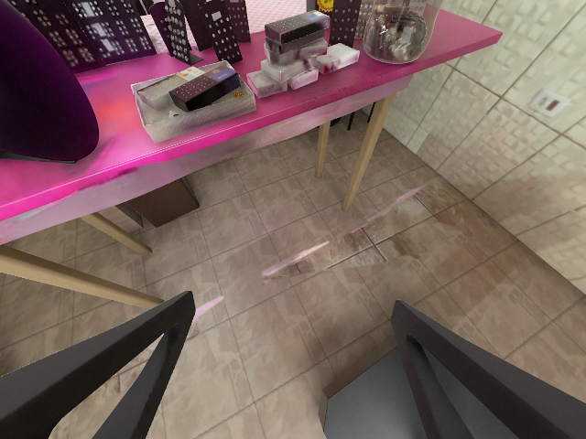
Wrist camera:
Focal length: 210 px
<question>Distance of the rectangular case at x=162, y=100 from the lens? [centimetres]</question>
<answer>35.3</answer>
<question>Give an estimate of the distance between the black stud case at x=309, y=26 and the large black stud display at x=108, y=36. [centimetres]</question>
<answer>44.4</answer>
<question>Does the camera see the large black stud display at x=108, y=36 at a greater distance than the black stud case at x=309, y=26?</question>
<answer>Yes.</answer>
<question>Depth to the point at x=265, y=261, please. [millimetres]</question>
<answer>1301</answer>
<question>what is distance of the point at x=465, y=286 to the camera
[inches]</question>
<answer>47.5</answer>
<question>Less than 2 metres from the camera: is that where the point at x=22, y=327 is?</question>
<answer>Yes.</answer>
